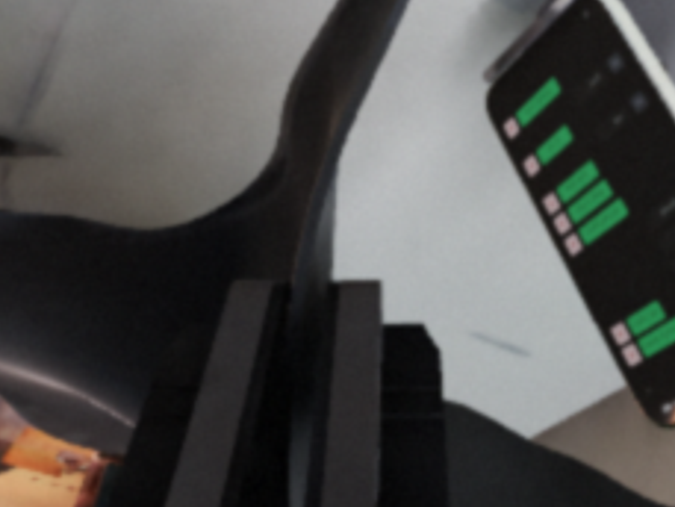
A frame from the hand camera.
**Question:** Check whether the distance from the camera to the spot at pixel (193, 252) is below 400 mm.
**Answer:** Yes.

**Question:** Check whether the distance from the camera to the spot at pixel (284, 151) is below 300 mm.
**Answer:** Yes.

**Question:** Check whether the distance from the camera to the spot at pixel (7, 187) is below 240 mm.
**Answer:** No.

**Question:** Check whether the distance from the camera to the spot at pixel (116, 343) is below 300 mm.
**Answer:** Yes.

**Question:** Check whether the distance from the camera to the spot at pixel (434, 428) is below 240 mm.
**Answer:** Yes.

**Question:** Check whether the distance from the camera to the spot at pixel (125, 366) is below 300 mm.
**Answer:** Yes.

